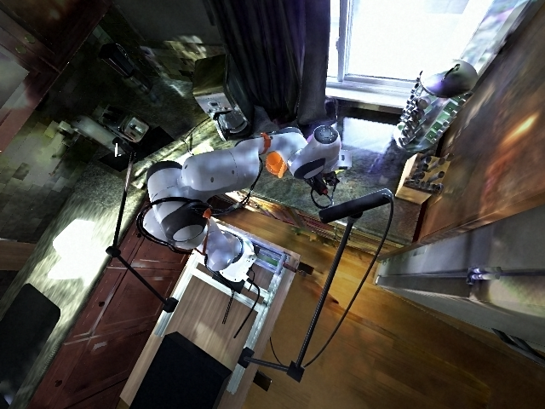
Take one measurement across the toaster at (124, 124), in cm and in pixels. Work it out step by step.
Real size ≈ 18.3 cm
Edges: (118, 134), (134, 111)
Size in pixels = sqrt((134 - 118)^2 + (134 - 111)^2) = 28 px
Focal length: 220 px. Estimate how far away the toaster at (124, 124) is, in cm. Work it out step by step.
Depth = focal length * real size / size in pixels = 220 * 18.3 / 28 = 143.8 cm
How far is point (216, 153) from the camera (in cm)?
50.5
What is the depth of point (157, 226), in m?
0.556
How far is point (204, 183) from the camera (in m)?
0.484
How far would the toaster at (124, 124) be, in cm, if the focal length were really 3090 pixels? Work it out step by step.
Depth = focal length * real size / size in pixels = 3090 * 18.3 / 28 = 2019.5 cm
